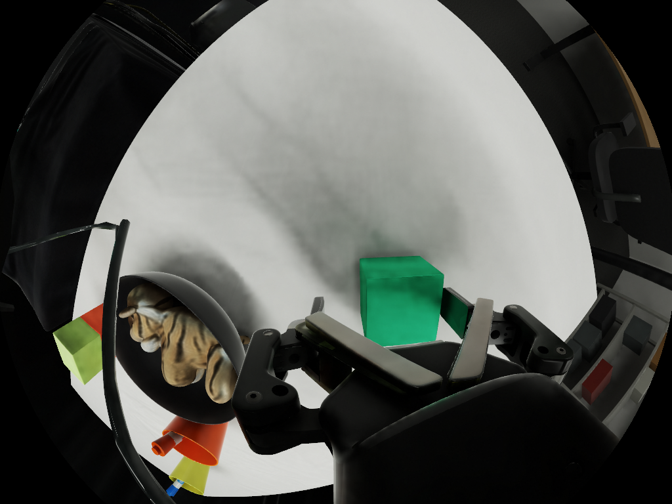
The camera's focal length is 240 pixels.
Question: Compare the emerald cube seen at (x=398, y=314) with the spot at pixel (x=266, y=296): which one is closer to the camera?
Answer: The emerald cube seen at (x=398, y=314), by the look of it.

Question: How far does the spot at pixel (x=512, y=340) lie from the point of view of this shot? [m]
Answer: 0.103 metres or so.

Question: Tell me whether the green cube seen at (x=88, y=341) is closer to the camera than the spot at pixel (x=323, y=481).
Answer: Yes.

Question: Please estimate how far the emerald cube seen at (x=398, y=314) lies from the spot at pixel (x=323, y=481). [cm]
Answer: The distance is about 43.6 centimetres.

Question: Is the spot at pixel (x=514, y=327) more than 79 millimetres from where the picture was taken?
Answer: Yes.

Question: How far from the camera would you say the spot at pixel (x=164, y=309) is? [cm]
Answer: About 16.6 centimetres.

